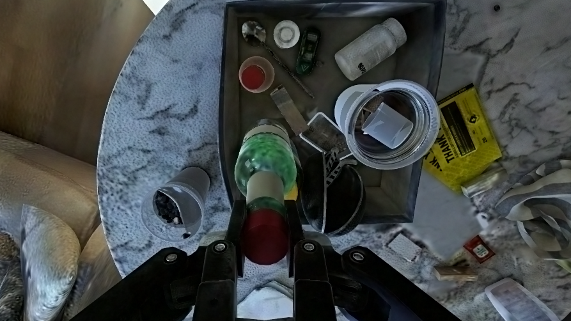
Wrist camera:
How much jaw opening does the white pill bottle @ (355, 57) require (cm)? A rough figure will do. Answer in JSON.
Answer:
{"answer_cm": 5}
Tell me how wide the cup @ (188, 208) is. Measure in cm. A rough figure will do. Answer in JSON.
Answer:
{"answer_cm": 11}
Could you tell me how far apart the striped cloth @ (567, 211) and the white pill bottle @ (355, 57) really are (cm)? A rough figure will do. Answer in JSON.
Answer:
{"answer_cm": 45}
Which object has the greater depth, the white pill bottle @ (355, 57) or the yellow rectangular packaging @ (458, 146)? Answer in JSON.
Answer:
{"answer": "yellow rectangular packaging"}
